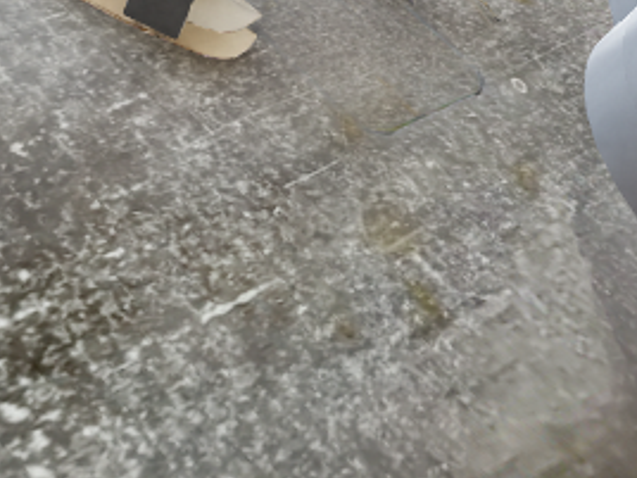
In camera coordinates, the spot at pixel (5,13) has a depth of 49.0 centimetres.
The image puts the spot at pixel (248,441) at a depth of 40.7 centimetres.
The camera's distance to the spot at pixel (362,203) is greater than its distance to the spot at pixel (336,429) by 7.6 centimetres.
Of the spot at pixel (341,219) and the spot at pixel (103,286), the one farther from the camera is the spot at pixel (341,219).
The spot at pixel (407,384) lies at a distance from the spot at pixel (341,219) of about 7.1 centimetres.
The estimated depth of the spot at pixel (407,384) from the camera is 44.9 centimetres.
